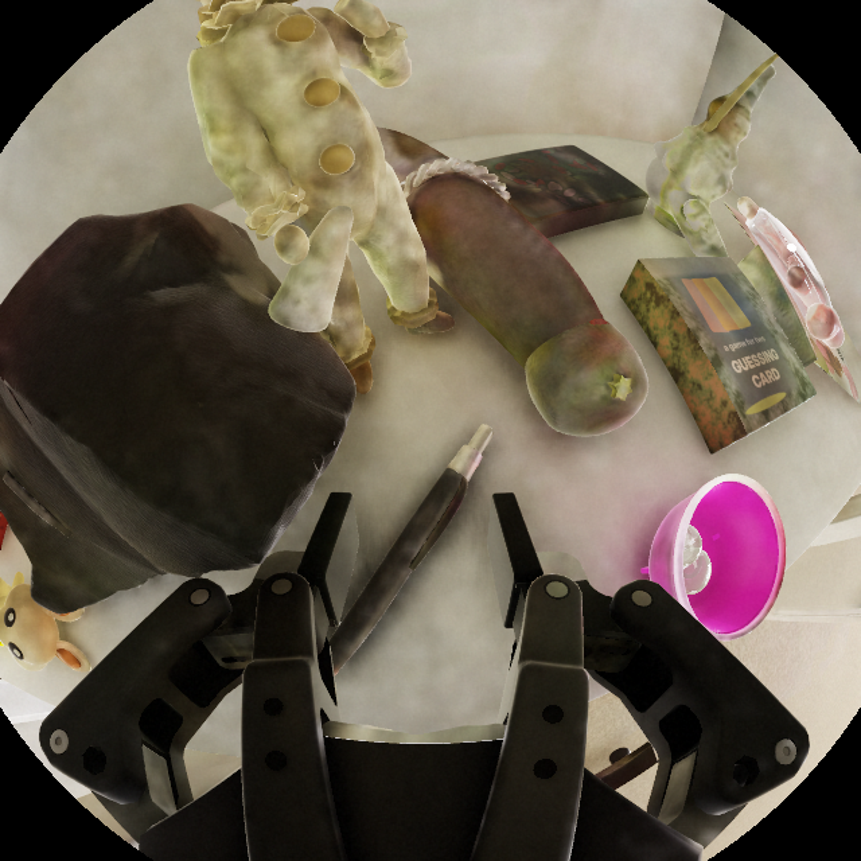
For alignment with the package near [795, 303], how should the TCP move across and up or down in its own frame? 245 millimeters right, 97 millimeters up
left or right to line up w/ the brown toy near [596, 369]? Right
Quick one: in the hand's frame, is the card game box near [737, 332] up or down from the tool line, and how far? 67 millimeters up
Current distance from fingertips to the pointed ornament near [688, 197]? Around 260 millimeters
